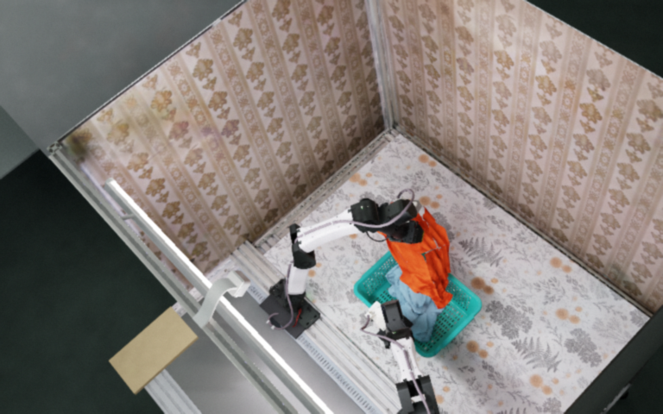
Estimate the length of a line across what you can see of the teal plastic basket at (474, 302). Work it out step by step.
True size ≈ 25.3 cm
Edge pixels: (432, 357), (466, 287)
Apparent size = sqrt((466 - 432)^2 + (357 - 287)^2) = 78 px
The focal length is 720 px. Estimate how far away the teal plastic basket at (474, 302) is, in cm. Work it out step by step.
Depth = focal length * true size / apparent size = 720 * 25.3 / 78 = 233.5 cm
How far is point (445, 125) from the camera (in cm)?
252.2
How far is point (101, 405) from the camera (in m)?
3.22
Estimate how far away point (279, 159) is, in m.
2.46
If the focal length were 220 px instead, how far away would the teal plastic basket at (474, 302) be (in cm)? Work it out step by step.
Depth = focal length * true size / apparent size = 220 * 25.3 / 78 = 71.4 cm
